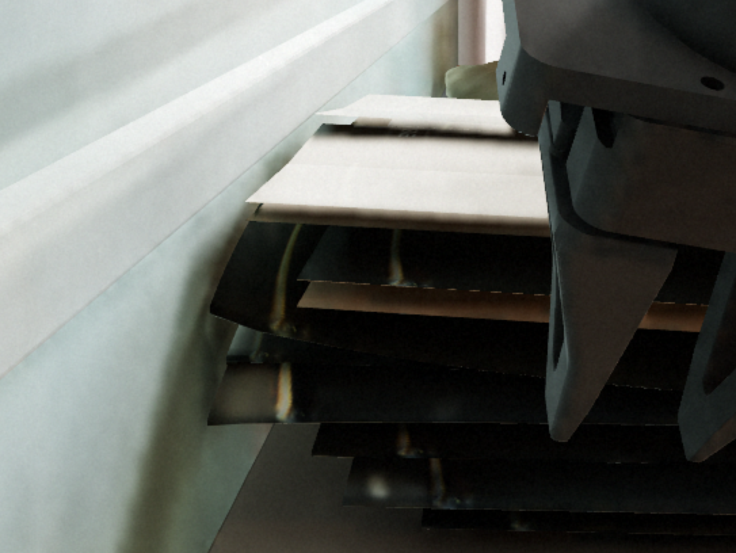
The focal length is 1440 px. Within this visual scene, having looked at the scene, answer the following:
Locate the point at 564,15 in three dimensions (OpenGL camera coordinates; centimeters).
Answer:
(3.2, 4.2, -23.2)

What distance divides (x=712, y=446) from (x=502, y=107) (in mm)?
106

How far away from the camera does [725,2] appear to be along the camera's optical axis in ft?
0.734

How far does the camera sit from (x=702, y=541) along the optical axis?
1.647 feet

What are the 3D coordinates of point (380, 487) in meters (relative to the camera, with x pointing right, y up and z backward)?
(0.004, -0.072, -0.496)

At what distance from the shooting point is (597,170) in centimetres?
23.1

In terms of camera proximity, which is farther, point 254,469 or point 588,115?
point 254,469

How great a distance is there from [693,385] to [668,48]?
0.334 ft

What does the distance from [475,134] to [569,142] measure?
1.147 ft

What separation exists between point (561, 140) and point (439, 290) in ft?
0.809

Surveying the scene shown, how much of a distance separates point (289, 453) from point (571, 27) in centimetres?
37.3

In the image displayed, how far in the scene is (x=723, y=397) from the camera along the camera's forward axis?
291 millimetres

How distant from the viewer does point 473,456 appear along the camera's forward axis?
505mm

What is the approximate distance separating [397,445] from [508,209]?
0.320ft

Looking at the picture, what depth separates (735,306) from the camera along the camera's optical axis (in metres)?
0.299

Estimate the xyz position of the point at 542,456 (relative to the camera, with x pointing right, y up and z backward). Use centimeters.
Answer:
(6.1, -6.2, -50.2)

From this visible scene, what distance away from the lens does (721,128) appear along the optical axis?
0.734 ft

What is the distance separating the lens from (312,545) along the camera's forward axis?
506mm

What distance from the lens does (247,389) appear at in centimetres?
50.1
